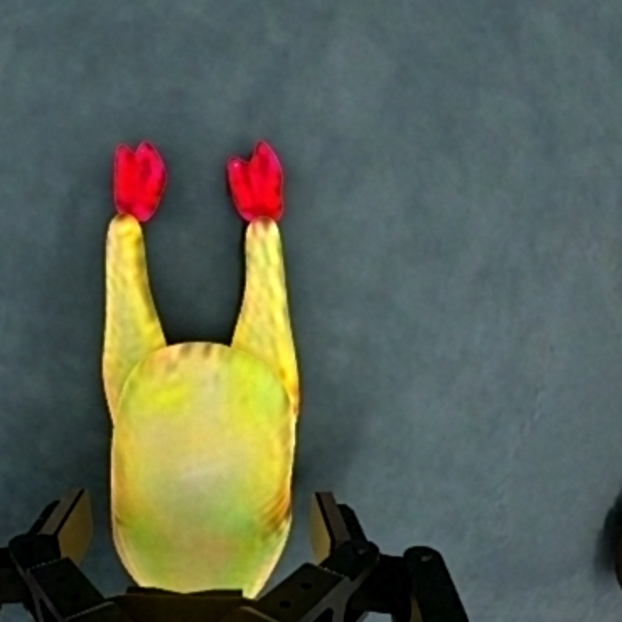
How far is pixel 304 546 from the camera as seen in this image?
0.714 ft

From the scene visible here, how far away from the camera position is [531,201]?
217mm

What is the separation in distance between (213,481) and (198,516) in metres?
0.01

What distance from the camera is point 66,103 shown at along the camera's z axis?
0.18 m

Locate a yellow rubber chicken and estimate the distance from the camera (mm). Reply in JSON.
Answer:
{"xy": [209, 526], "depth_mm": 147}

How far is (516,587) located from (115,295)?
266 millimetres

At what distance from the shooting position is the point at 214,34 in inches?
7.35

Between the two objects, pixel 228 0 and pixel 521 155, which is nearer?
pixel 228 0

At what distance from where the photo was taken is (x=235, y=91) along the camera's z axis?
0.627 ft

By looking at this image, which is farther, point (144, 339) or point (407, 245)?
point (407, 245)

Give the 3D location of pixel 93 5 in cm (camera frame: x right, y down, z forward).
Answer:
(-8.9, -13.9, 17.6)

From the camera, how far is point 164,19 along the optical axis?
18.2 centimetres

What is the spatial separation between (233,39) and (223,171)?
60mm

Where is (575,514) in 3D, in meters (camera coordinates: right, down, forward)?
(0.158, 0.111, 0.243)

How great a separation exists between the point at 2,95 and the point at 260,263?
5.51 inches

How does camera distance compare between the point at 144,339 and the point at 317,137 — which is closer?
the point at 144,339

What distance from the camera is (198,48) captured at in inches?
7.34

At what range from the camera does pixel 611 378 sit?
0.774 ft
